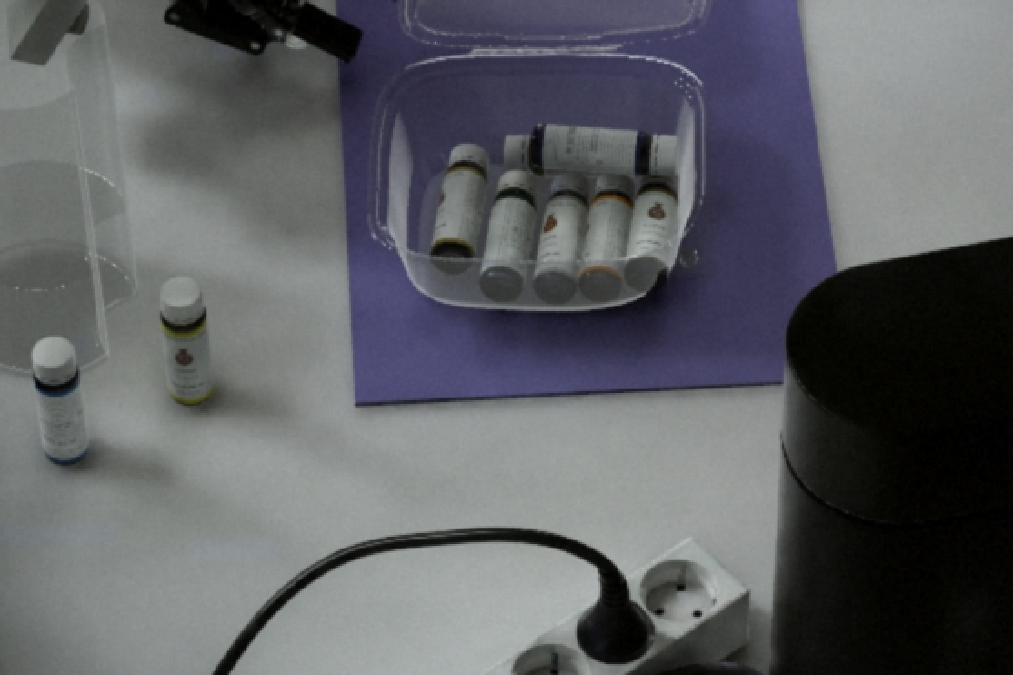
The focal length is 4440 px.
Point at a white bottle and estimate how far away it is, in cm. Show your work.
Pixel: (519, 204)
Edges: (489, 222), (532, 229)
Size in the image = √((532 - 489)² + (229 - 222)²) = 44 px
True size ≈ 2.3 cm
Distance = focal length × true size / size in the image = 4440 × 2.3 / 44 = 232.1 cm
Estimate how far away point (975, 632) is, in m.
2.033
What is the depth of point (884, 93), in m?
2.466
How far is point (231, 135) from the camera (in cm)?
244.7
